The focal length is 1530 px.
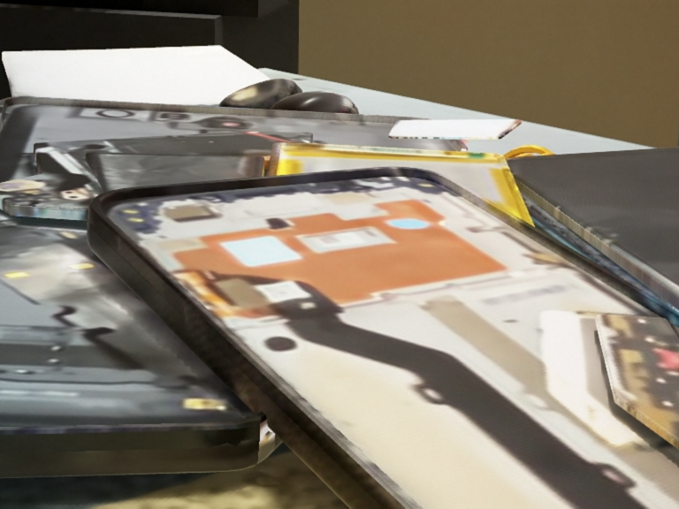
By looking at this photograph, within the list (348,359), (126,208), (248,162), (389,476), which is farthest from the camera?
(248,162)

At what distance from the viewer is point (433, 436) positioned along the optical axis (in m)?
0.186

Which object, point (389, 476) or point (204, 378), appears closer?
point (389, 476)

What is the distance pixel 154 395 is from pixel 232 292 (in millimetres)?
26

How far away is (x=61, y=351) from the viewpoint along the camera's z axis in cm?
21.7

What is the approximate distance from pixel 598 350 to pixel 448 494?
50mm

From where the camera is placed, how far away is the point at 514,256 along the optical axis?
0.813 feet

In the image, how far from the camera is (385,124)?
0.380m

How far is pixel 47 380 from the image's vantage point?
20.7 cm

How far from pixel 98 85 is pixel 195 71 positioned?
3.6 cm

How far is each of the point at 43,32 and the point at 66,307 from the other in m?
0.408

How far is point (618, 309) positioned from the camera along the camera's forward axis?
22.9 cm

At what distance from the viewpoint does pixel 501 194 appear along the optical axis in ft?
0.994

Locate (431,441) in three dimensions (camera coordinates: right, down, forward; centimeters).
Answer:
(1.1, 2.3, 18.5)

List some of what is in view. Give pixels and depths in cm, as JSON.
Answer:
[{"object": "small circuit board", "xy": [668, 401], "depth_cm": 19.4}]

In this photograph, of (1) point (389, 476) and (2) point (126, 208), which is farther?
(2) point (126, 208)

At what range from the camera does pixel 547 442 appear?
0.187 metres

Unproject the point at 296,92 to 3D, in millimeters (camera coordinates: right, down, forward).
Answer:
(-11, -43, 404)
